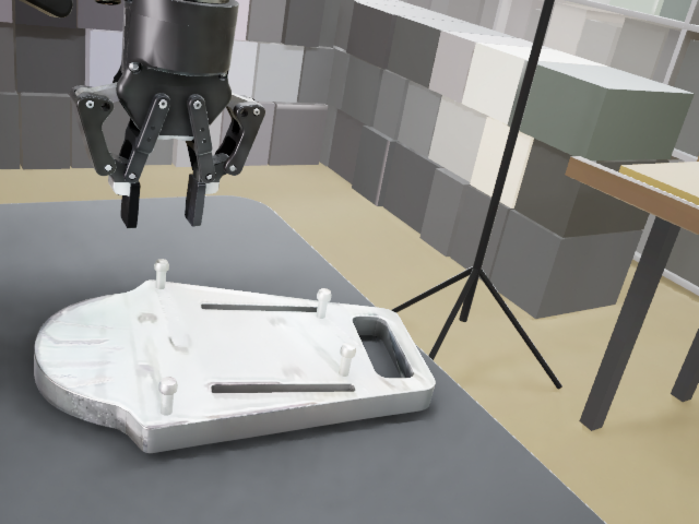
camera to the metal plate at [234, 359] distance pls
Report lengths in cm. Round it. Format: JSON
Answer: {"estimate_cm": 51}
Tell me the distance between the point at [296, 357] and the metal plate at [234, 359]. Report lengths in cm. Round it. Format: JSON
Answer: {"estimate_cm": 5}
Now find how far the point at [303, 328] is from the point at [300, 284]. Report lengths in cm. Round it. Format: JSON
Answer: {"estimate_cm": 11}
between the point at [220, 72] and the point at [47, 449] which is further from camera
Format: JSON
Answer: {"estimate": "point at [220, 72]"}
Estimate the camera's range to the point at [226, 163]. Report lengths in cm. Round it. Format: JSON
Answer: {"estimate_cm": 55}
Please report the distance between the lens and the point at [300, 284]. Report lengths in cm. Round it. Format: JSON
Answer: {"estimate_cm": 67}
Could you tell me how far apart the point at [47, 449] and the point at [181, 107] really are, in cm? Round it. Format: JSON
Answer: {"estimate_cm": 25}
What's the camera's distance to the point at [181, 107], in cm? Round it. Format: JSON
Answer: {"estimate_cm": 51}
